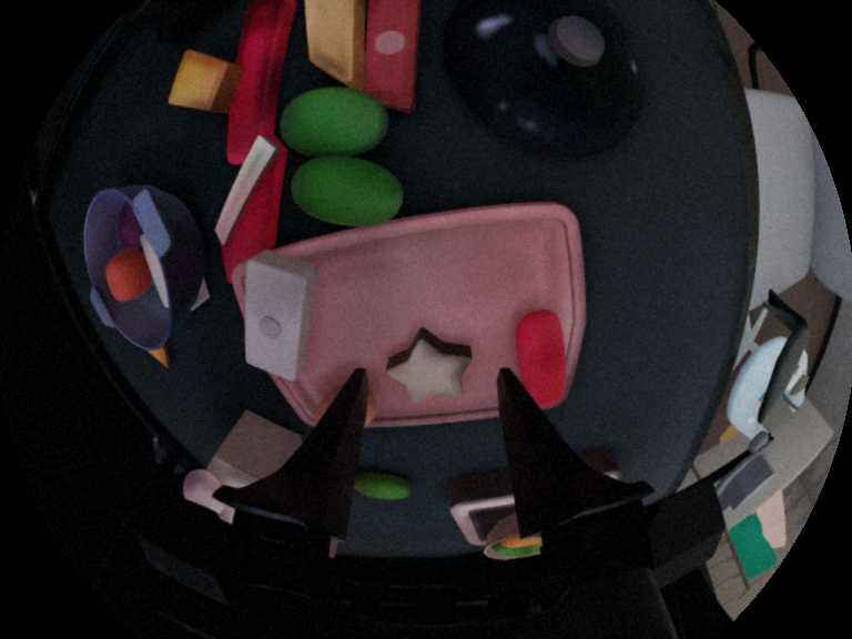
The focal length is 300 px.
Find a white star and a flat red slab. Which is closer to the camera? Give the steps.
White star: at (439, 377), depth ≈ 18.3 cm
Flat red slab: at (249, 225), depth ≈ 15.6 cm
Compare the depths: 15.6 < 18.3
Closer: flat red slab
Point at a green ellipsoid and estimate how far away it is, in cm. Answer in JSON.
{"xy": [368, 198], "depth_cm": 12.8}
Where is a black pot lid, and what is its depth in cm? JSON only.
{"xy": [566, 50], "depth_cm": 8.0}
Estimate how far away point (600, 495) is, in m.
0.06
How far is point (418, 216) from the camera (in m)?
0.15
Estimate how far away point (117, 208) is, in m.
0.13
